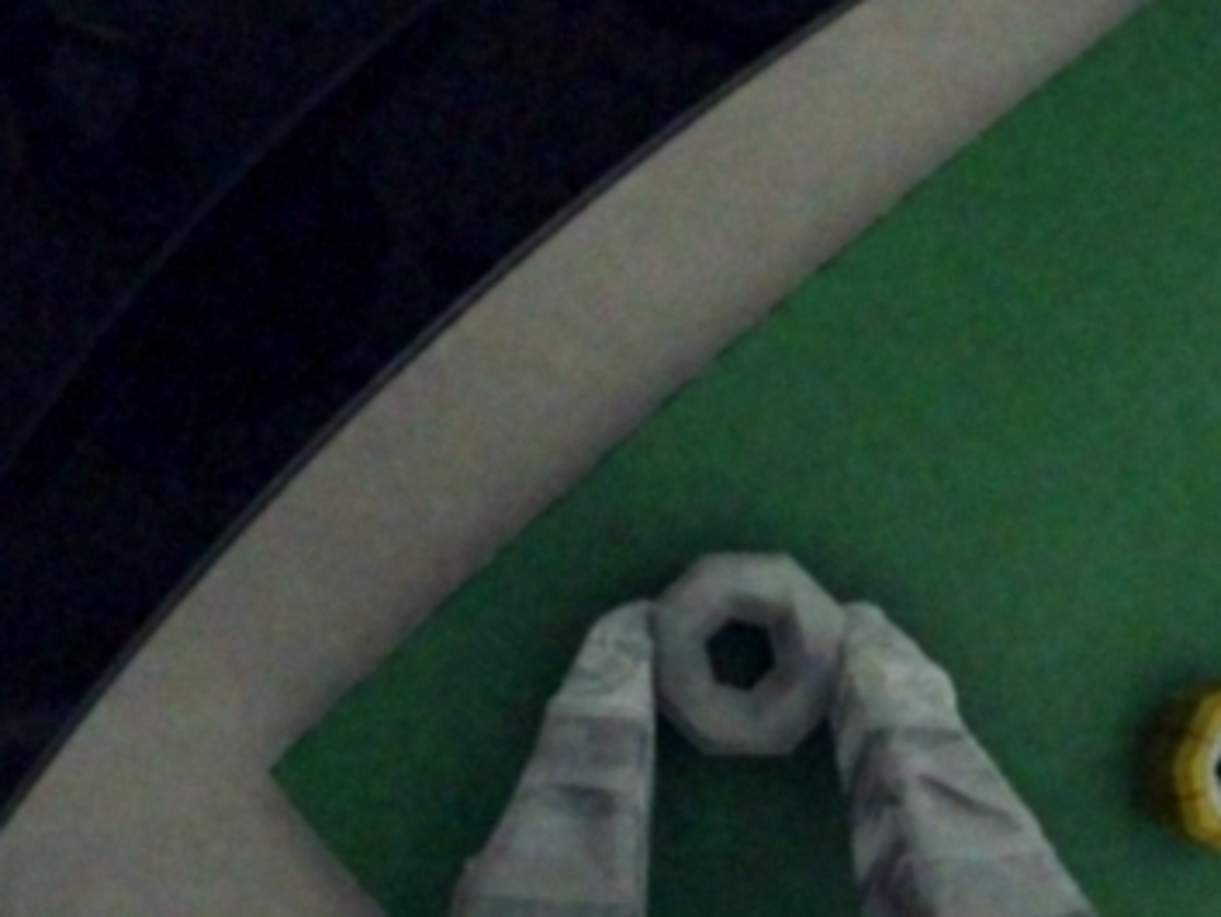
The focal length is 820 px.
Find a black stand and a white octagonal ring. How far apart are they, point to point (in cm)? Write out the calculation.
Black stand: pixel (91, 109), depth ≈ 13.3 cm
White octagonal ring: pixel (741, 721), depth ≈ 10.8 cm
Gap in the image plane ≈ 18.4 cm
Depth gap = 13.3 − 10.8 = 2.5 cm
Total distance = √(gap in the image plane² + depth gap²) = √(18.4² + 2.5²) = 18.6 cm
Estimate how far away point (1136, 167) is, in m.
0.153
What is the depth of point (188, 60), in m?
0.145
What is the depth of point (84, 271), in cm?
13.2
